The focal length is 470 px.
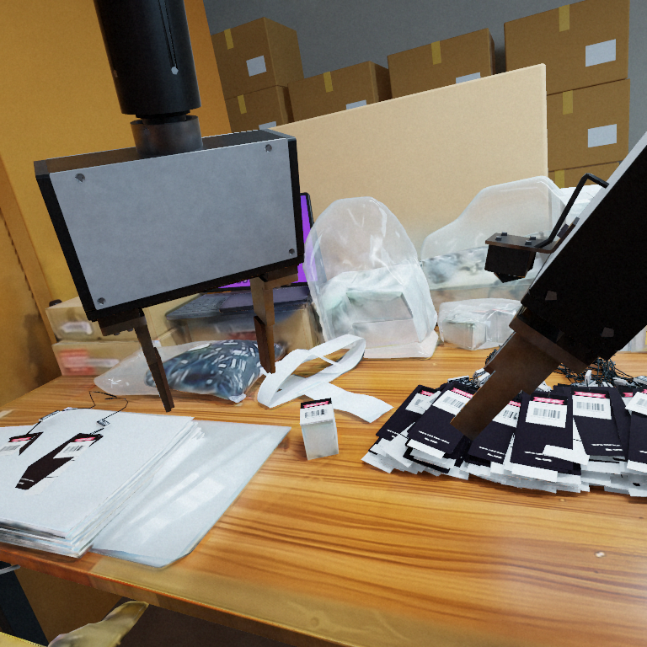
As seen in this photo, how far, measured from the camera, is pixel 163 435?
59.4cm

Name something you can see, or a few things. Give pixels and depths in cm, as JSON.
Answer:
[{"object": "clear bag", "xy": [365, 243], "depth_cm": 73.8}, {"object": "small white block", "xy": [312, 413], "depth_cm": 54.3}, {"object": "flat poly bags", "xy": [156, 536], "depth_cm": 45.9}]

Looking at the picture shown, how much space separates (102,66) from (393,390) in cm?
119.5

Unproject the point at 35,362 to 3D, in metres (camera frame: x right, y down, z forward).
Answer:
(-0.713, 0.097, 1.155)

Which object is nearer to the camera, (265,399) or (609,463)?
(609,463)

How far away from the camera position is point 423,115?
2.911ft

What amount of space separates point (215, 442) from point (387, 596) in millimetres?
311

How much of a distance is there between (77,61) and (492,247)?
1323 millimetres

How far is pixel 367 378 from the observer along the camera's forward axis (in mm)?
720

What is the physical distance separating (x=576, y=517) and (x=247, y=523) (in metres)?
0.299

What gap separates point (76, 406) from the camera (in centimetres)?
81.6

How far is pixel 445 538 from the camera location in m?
0.399

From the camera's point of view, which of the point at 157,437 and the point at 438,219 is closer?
the point at 157,437

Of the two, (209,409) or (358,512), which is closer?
(358,512)

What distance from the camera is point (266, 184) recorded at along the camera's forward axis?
0.285 metres

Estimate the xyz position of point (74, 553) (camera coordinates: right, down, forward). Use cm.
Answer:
(-24.0, 22.1, 44.9)

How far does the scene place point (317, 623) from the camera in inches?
13.54

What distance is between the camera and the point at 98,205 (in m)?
0.244
